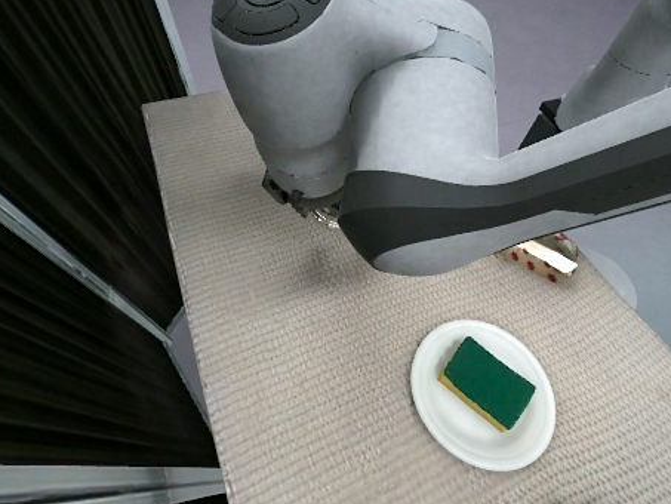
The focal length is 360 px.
(1) Which of the spot at (502, 458) and the spot at (332, 64) is the camera farther from?
Solution: Farther: the spot at (502, 458)
(2) How far into the scene is the spot at (424, 9), counting from the camera?
Solution: It's roughly 20.1 cm from the lens.
(3) If you stretched a string from the spot at (424, 9) straight to the spot at (502, 458), how long would it be?
Solution: Straight line: 44.3 cm.
(4) By how much does the camera's distance to the spot at (562, 392) exceed its distance to the spot at (625, 138)?
Solution: The gap is 31.4 cm.
(5) distance from camera to the spot at (467, 91)?
Solution: 19.7 cm, roughly.
(6) what depth is the spot at (415, 186) at
Solution: Looks like 18.0 cm.
